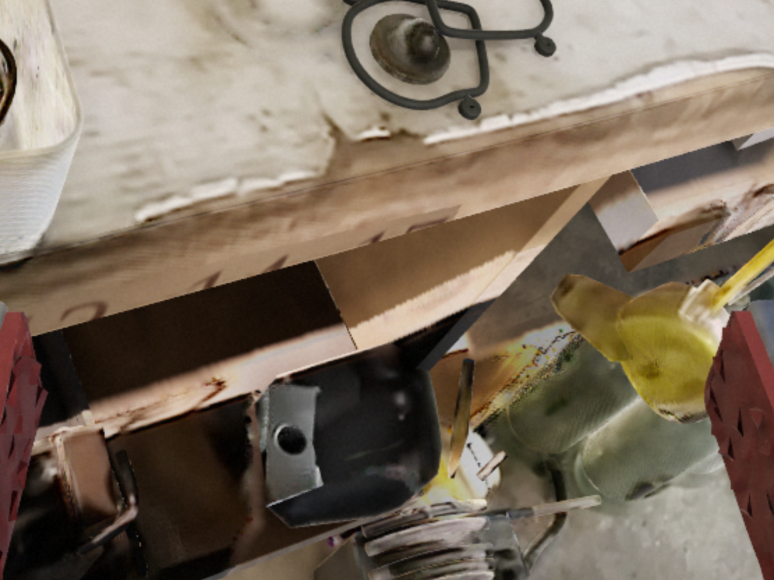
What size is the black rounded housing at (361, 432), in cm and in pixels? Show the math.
Actual size ≈ 10.9 cm
Edge pixels: (259, 446), (439, 422)
Apparent size = √((439 - 259)² + (446 - 422)²) = 182 px
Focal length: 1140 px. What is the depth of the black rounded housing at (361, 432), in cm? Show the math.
Depth = focal length · actual size / apparent size = 1140 · 10.9 / 182 = 68.3 cm
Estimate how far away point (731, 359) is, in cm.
14.1
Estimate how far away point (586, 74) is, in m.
0.310
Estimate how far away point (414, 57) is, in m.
0.286
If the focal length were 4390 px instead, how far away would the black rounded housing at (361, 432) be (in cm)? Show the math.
Depth = focal length · actual size / apparent size = 4390 · 10.9 / 182 = 262.9 cm
